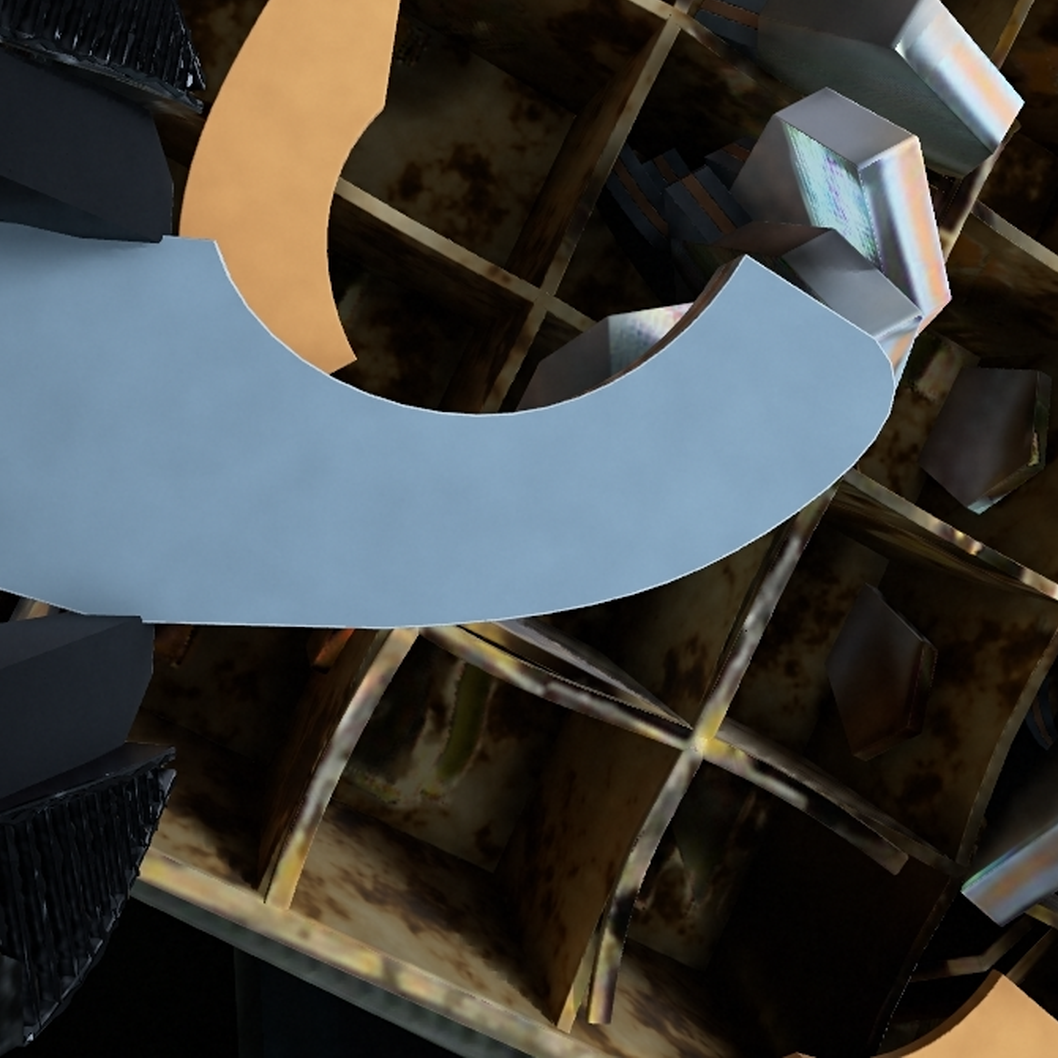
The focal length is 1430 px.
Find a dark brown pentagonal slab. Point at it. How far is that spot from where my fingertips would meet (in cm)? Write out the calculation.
Where the fingertips would meet: at (152, 428), depth: about 20.0 cm
Dark brown pentagonal slab: at (979, 466), depth: about 40.4 cm
Ahead = object depth - fingertip depth = 40.4 - 20.0 = 20.4 cm
Right of the fingertips: about 16.9 cm
Down from the fingertips: about 0.7 cm
Total distance = sqrt(ahead^2 + right^2 + down^2) = sqrt(20.4^2 + 16.9^2 + 0.7^2) = 26.5 cm
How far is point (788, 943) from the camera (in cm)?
39.5
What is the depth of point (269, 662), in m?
0.406
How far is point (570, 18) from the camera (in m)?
0.345
